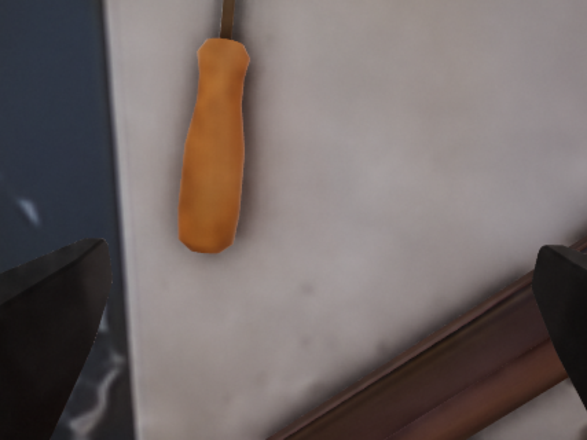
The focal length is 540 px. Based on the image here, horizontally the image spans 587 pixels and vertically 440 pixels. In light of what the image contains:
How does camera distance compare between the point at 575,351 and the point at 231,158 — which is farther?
the point at 231,158

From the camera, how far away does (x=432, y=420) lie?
0.887 feet

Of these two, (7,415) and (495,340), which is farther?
(495,340)

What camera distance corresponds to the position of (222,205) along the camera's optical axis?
252 mm

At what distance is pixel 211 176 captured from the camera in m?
0.249

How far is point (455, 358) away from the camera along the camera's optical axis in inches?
10.41

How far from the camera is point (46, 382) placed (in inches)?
3.40

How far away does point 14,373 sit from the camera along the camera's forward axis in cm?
7.8

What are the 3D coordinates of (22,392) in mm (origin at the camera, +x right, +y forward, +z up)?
(-40, 80, -25)

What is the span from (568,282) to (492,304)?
175mm

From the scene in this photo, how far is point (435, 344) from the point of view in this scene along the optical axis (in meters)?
0.264

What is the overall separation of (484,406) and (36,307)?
242 millimetres

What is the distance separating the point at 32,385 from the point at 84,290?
0.019 m

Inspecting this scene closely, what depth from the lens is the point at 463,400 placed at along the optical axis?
0.881ft

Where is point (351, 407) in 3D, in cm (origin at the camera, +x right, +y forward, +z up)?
(2.9, 27.0, -9.3)

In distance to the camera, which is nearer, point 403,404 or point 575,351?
point 575,351
